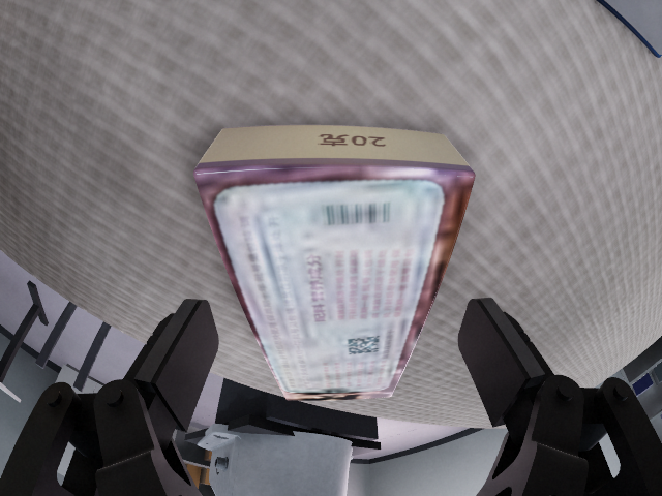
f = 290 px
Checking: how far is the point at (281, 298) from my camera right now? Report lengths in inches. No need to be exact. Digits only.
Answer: 3
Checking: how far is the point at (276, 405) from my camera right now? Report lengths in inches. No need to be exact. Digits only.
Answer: 9
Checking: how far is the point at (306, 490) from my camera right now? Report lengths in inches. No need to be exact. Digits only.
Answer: 8
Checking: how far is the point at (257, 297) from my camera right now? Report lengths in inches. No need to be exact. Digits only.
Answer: 3
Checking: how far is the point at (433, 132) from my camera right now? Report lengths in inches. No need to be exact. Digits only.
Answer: 3
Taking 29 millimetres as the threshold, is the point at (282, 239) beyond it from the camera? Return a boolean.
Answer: True
